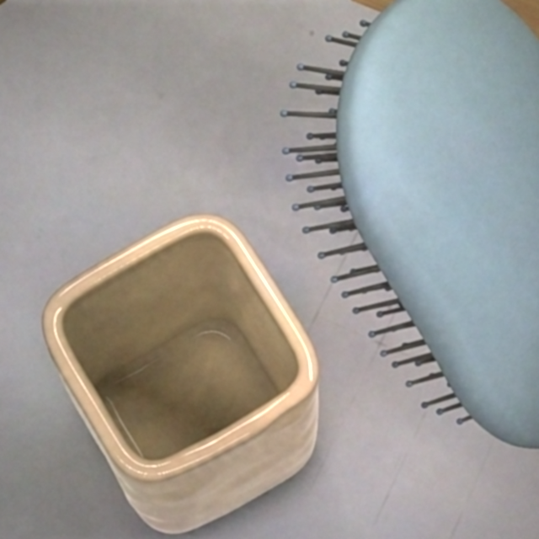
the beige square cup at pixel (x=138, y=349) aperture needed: 8.1 centimeters
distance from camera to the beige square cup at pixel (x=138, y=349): 57.4 centimeters
